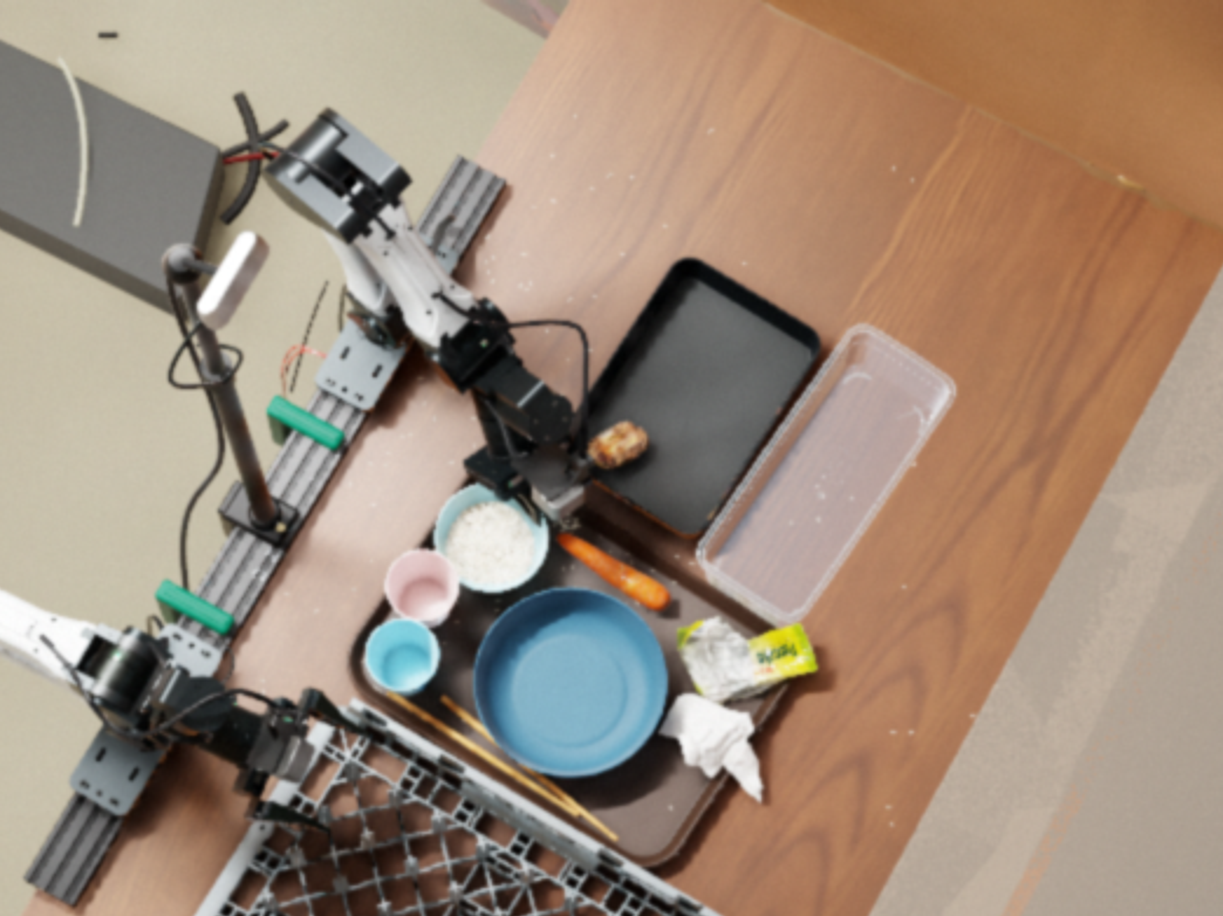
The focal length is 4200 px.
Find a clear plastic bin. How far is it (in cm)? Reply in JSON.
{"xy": [830, 502], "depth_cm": 447.7}
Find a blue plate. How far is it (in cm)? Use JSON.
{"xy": [542, 666], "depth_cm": 441.8}
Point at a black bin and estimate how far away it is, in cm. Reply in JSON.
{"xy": [732, 359], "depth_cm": 451.1}
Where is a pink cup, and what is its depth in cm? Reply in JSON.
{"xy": [427, 582], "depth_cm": 443.4}
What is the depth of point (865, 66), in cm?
459.8
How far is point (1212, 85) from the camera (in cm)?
423.4
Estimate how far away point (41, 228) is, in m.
5.204
